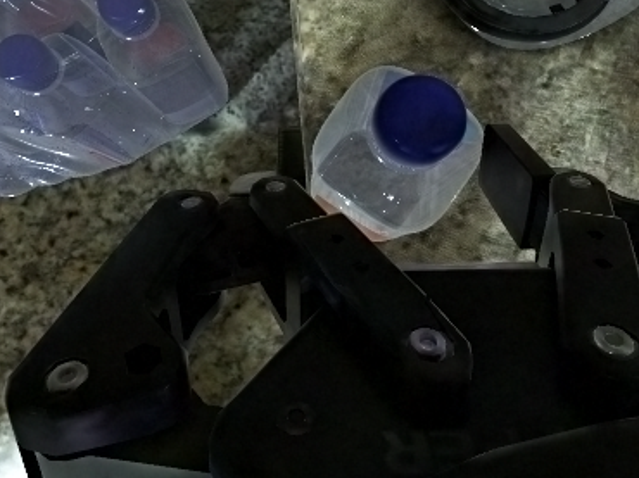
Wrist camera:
**How far does the water bottle pack at pixel <85, 137> lie from the point of view of this shot?**
Approx. 35.5 centimetres.

**What's the camera depth reading for the surface at <244, 451>?**
Approx. 7.1 centimetres.

**Kindly provide the distance between the water bottle pack at pixel <85, 137> and the surface at <244, 451>.**
Approx. 33.5 centimetres.

**Distance between the surface at <588, 199> and the surface at <442, 275> please**
Approx. 4.4 centimetres.

